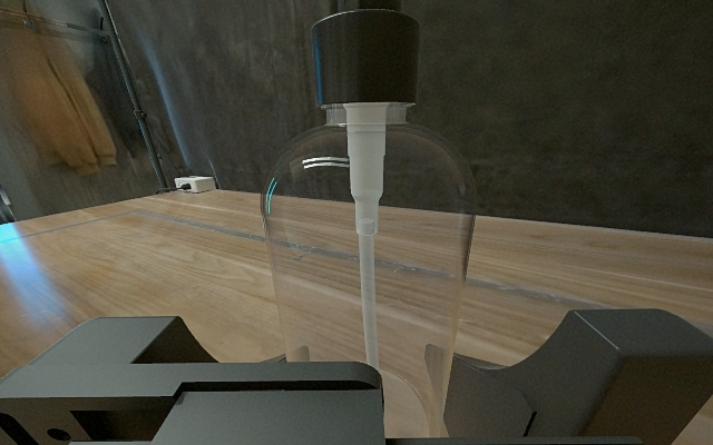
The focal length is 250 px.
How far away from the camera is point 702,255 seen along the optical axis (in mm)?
311

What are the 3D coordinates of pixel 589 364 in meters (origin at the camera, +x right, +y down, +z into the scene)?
(0.042, 0.026, 0.046)

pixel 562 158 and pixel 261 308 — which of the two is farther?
pixel 562 158

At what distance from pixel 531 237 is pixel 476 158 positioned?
0.617 feet

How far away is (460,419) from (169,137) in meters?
1.23

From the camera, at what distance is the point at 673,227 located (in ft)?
1.30

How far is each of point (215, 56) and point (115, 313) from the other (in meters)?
0.74

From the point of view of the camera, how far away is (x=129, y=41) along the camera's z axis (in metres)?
0.88

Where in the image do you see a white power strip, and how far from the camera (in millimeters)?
[206, 184], 899 millimeters

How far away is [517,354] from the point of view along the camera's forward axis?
19.2 centimetres

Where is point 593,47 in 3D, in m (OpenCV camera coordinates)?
(0.357, -0.265, 0.380)

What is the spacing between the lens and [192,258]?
0.38m

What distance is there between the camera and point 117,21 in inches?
33.84

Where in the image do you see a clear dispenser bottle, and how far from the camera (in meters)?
(397,280), 0.060 meters

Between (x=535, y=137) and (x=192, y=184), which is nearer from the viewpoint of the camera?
(x=535, y=137)

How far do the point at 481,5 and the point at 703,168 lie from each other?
0.42 meters

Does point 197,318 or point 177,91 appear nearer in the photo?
point 197,318

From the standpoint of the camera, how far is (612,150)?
405 millimetres

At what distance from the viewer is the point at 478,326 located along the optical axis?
22.1cm
